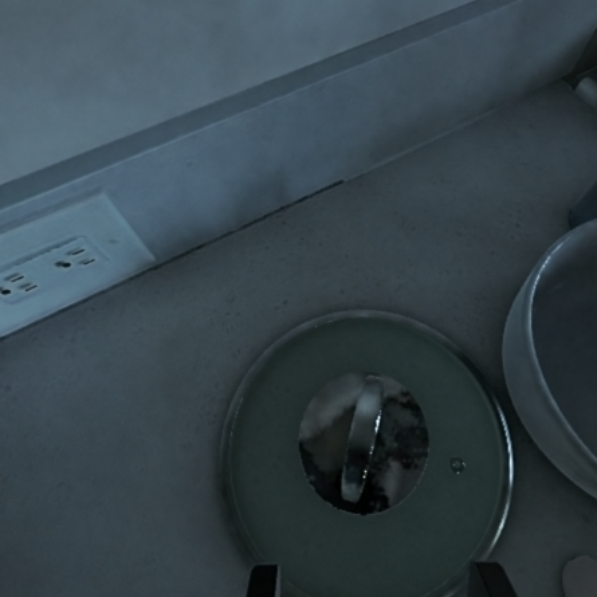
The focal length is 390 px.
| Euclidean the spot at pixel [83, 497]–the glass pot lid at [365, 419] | 18 cm |
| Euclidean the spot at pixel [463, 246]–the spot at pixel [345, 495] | 21 cm |
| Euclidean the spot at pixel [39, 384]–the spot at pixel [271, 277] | 18 cm |
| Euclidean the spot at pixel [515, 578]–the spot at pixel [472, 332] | 14 cm |
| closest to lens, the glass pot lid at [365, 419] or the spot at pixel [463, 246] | the glass pot lid at [365, 419] |
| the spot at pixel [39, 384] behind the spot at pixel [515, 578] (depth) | 7 cm |
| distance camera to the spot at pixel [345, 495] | 20 cm |
